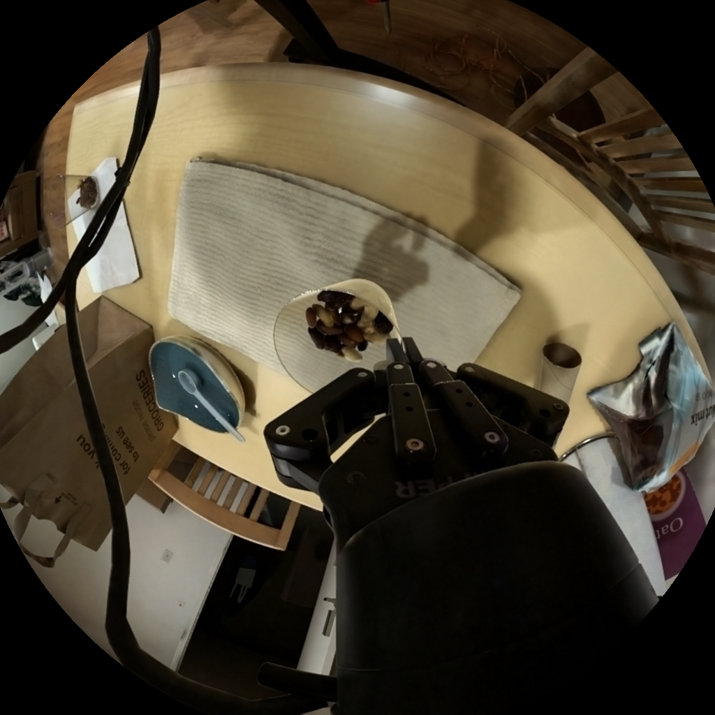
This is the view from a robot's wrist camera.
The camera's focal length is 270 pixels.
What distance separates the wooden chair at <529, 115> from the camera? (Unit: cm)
approximately 22.5 cm
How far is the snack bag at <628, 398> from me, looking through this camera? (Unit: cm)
approximately 21.9 cm
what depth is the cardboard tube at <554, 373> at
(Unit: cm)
approximately 21.2 cm
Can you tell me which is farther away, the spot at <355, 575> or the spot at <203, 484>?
the spot at <203, 484>
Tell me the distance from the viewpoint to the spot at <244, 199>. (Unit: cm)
approximately 20.8 cm
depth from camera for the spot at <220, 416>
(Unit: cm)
approximately 36.5 cm
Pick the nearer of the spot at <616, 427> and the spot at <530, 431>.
the spot at <530, 431>
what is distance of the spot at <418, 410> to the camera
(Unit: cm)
approximately 8.9 cm
